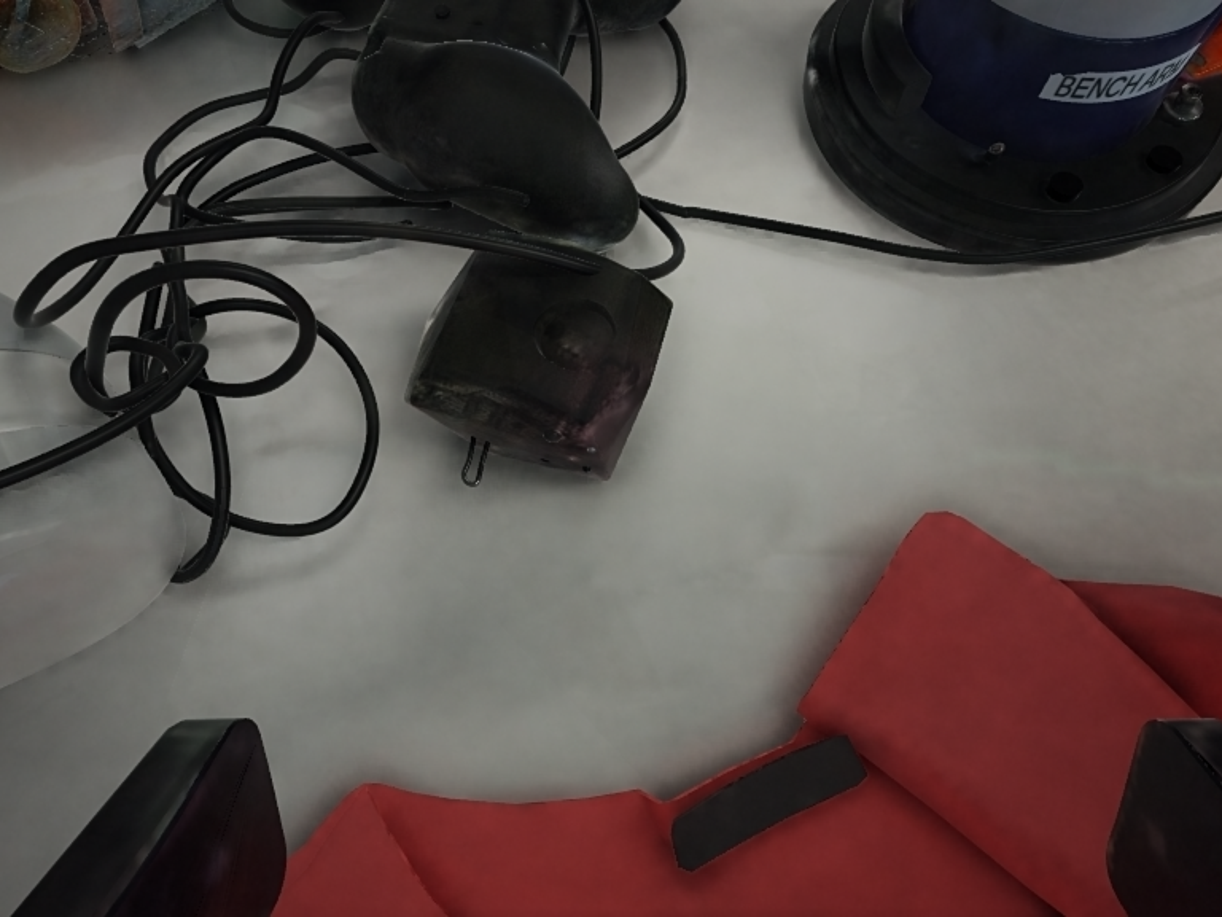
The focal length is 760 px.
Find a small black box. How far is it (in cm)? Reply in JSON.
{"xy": [530, 373], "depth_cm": 19.7}
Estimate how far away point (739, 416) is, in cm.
25.0
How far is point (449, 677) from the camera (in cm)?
21.7
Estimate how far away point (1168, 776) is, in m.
0.070
